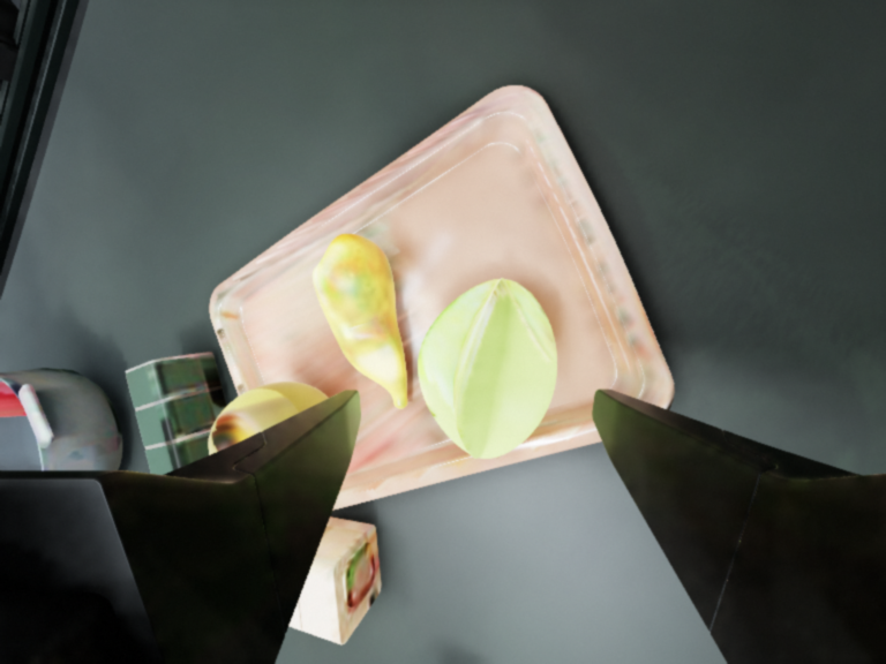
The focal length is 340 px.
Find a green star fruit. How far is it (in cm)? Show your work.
Location: (488, 363)
Endpoints: (449, 304), (533, 431)
Size in the image = sqrt((533 - 449)^2 + (431 - 304)^2) = 152 px
Physical size: about 5.8 cm
Distance from the camera = focal length * physical size / size in the image = 340 * 5.8 / 152 = 13.0 cm
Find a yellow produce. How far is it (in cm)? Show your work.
Location: (343, 292)
Endpoints: (331, 327), (396, 317)
Size in the image = sqrt((396 - 331)^2 + (327 - 317)^2) = 66 px
Physical size: about 3.1 cm
Distance from the camera = focal length * physical size / size in the image = 340 * 3.1 / 66 = 16.0 cm
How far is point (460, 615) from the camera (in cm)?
17.9
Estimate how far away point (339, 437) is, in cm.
8.9
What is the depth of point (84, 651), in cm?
3.5
